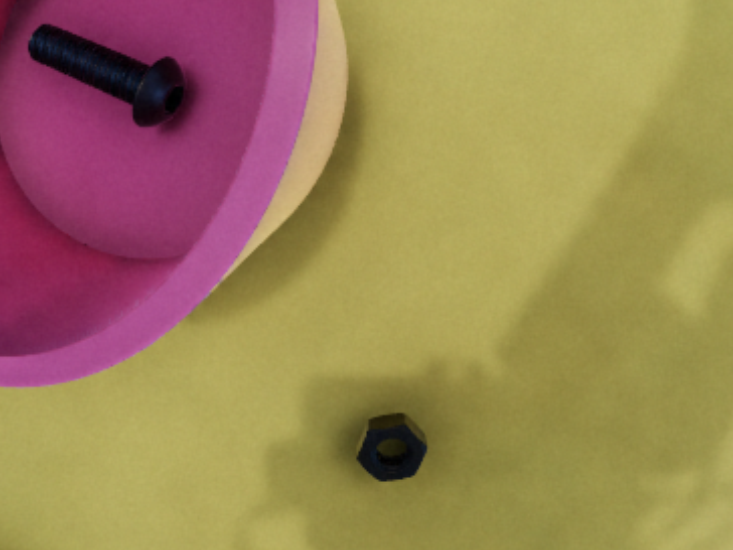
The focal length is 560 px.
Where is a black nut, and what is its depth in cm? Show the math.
Position in the image: (397, 466)
Endpoints: (356, 447), (426, 447)
Size in pixels = 426 − 356 = 70 px
Physical size ≈ 1.5 cm
Depth = focal length × physical size / size in pixels = 560 × 1.5 / 70 = 12.0 cm
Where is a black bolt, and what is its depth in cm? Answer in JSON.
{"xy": [131, 87], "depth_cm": 9.2}
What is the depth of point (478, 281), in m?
0.108
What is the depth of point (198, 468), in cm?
12.6
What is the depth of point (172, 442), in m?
0.125
